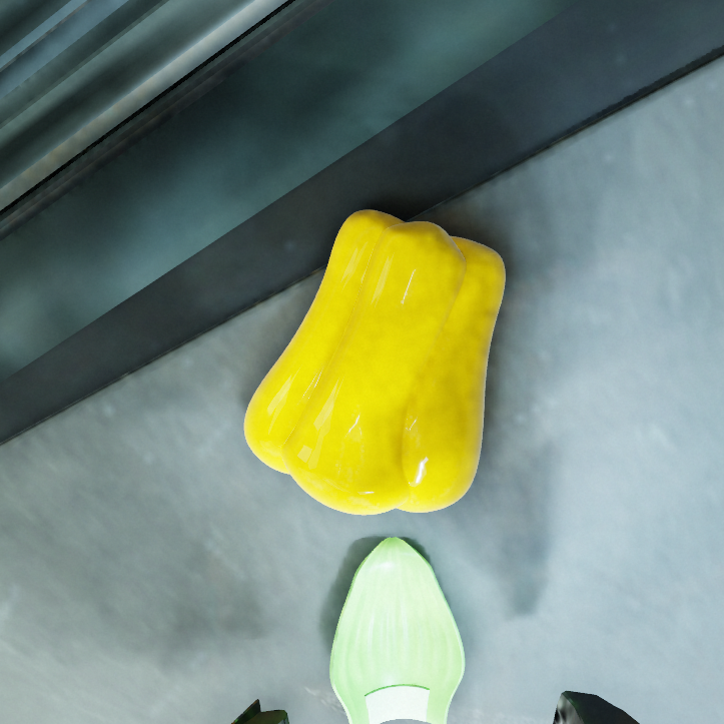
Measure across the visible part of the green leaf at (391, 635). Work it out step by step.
True span ~ 3.1 cm
Edge pixels: (333, 642), (458, 629)
Span in the image = sqrt((458 - 333)**2 + (642 - 629)**2) = 126 px
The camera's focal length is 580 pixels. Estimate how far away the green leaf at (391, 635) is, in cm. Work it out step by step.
Depth = focal length * true span / span in the image = 580 * 3.1 / 126 = 14.3 cm
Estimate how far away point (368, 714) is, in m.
0.153
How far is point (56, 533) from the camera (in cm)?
13.7
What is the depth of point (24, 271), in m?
0.117
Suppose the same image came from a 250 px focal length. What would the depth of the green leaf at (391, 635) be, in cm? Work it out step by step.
Depth = focal length * true span / span in the image = 250 * 3.1 / 126 = 6.2 cm
